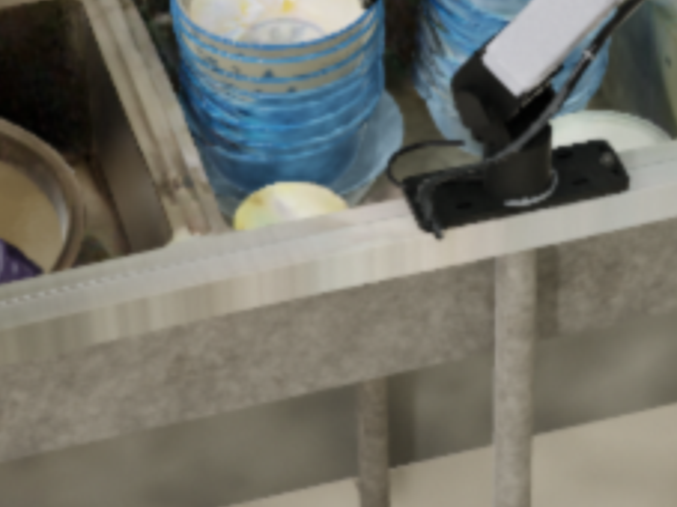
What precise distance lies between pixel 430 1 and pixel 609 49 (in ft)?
0.711

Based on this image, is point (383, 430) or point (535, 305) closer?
point (535, 305)

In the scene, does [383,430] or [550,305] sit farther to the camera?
[383,430]

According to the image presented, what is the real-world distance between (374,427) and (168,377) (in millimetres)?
816

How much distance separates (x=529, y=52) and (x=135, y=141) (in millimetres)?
426

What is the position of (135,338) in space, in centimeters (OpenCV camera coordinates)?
(-18.3, 7.7, 243.2)

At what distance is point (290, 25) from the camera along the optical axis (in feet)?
8.754

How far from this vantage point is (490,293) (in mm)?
2526

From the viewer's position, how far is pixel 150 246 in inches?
100.13

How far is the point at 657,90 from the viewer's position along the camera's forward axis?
8.787 ft

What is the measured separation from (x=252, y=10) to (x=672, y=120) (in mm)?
434

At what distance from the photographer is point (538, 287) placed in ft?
8.331

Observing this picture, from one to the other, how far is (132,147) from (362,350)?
11.35 inches

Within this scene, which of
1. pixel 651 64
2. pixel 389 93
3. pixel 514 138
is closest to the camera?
pixel 514 138

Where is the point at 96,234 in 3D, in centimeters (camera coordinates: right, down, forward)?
(-24.3, -2.0, 270.9)

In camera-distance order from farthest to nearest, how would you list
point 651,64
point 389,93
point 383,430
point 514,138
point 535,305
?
point 383,430
point 389,93
point 651,64
point 535,305
point 514,138

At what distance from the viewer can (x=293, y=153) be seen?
261.7 cm

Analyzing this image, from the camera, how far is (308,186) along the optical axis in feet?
8.433

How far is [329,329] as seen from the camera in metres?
2.495

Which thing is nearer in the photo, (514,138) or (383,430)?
(514,138)

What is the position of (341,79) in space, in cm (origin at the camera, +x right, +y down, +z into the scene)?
(0.3, -16.7, 256.6)

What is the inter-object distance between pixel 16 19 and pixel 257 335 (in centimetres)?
44.8

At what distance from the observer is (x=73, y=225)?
2540mm
